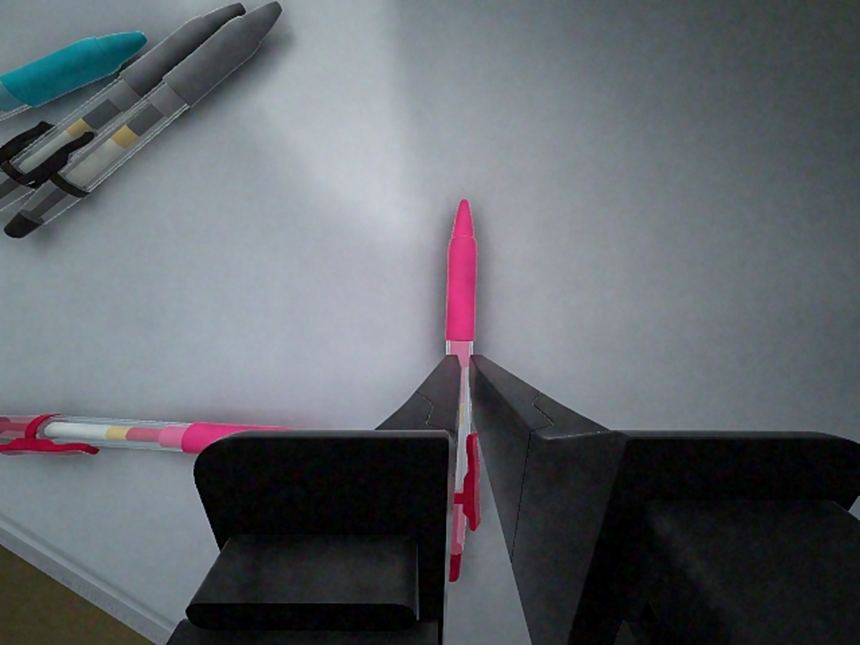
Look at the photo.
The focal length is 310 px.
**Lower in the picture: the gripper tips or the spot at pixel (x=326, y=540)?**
the spot at pixel (x=326, y=540)

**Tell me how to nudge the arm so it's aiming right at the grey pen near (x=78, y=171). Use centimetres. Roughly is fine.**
left: 15; up: 7

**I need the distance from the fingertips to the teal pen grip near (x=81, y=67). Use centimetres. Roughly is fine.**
20

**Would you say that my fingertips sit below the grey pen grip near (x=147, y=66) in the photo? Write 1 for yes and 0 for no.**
1

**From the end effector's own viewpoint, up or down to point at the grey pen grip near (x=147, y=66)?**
up

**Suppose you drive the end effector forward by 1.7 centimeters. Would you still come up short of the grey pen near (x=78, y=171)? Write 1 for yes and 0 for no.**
1

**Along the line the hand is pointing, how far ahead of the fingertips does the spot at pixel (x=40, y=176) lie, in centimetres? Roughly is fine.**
4

